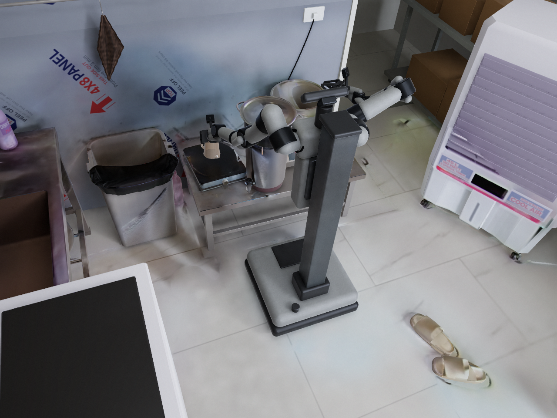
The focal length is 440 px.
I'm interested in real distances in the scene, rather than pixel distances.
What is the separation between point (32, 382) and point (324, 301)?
1429 millimetres

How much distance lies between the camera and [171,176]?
7.716 ft

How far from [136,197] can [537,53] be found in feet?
6.815

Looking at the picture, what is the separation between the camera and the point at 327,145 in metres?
1.567

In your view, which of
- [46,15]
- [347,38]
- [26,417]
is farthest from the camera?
[347,38]

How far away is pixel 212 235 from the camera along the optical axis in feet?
8.421

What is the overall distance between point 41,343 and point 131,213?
1356 millimetres

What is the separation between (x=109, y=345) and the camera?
3.785 ft

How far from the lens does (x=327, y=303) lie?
2241 mm

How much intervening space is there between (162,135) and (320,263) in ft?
3.839

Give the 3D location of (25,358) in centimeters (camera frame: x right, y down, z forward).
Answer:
(-63.6, 37.5, 112.0)

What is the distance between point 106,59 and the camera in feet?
6.831

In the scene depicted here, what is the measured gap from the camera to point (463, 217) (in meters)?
2.818

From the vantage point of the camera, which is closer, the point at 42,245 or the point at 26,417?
the point at 26,417

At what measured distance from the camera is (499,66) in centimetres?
215.9

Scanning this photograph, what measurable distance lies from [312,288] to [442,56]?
242.1 centimetres

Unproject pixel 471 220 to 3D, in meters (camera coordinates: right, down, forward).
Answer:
(1.212, 0.072, 2.784)

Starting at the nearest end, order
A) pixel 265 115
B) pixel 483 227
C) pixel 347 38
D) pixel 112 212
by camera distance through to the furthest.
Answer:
1. pixel 265 115
2. pixel 112 212
3. pixel 347 38
4. pixel 483 227

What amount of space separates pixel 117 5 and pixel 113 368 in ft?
5.360

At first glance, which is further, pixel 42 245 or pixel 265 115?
pixel 42 245

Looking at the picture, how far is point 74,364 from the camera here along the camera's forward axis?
3.662 feet

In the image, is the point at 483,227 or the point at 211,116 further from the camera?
the point at 483,227

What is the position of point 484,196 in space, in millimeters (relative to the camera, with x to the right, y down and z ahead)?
(1213, -75, 2611)
